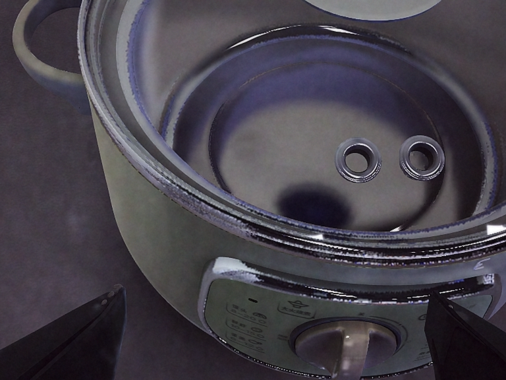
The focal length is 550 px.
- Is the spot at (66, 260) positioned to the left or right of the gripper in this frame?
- Left.
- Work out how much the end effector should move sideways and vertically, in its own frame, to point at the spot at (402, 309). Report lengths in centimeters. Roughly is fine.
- 5 cm to the right, 3 cm down.
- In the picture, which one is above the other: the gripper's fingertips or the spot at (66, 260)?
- The spot at (66, 260).
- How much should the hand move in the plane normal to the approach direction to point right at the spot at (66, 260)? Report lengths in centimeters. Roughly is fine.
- 12 cm to the left, 8 cm down.
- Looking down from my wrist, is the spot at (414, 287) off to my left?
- No.
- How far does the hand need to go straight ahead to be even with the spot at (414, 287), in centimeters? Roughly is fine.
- 5 cm.
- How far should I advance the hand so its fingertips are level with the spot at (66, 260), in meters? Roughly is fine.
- 0.17 m.
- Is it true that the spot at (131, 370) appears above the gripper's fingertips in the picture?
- No.
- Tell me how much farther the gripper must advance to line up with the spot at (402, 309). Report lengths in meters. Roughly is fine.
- 0.05 m.
